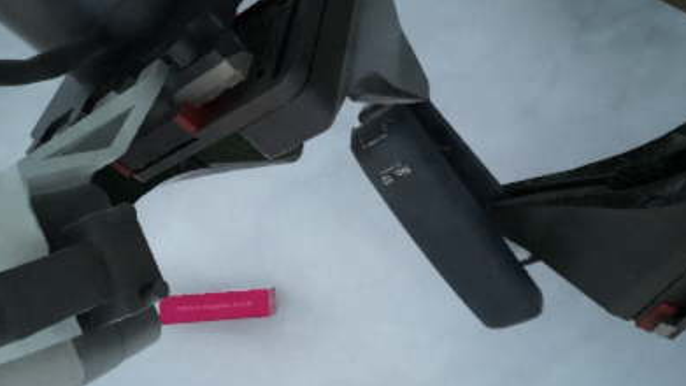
viewer distance to the spot at pixel 288,71: 13.9 cm.
the magenta white staple box located at 234,309/the spot at pixel 155,158 farther from lens: The magenta white staple box located at 234,309.
estimated depth of the spot at pixel 650,186: 27.9 cm.
range to the black stapler located at 421,141: 27.8 cm.
distance camera to the spot at pixel 157,44: 15.4 cm.
measured depth of the spot at pixel 188,116: 15.2 cm.
which farther the spot at pixel 385,7 or the spot at pixel 278,123: The spot at pixel 385,7.
